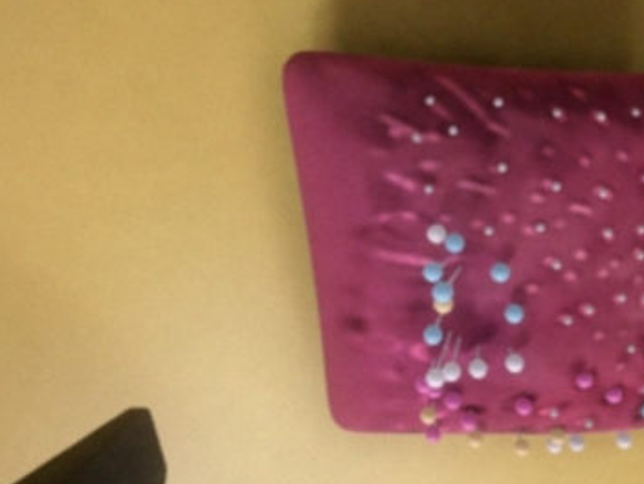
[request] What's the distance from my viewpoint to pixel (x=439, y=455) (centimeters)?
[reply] Depth: 20.7 cm.
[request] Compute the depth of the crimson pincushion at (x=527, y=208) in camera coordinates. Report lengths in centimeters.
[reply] It's about 14.6 cm away.
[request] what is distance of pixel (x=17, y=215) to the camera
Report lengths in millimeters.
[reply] Approximately 206 mm.
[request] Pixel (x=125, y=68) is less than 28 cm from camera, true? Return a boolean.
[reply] True
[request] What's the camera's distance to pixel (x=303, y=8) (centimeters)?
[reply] I'd say 17.7 cm.
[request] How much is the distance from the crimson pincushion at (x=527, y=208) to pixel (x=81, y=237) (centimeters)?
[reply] Straight line: 11.9 cm.
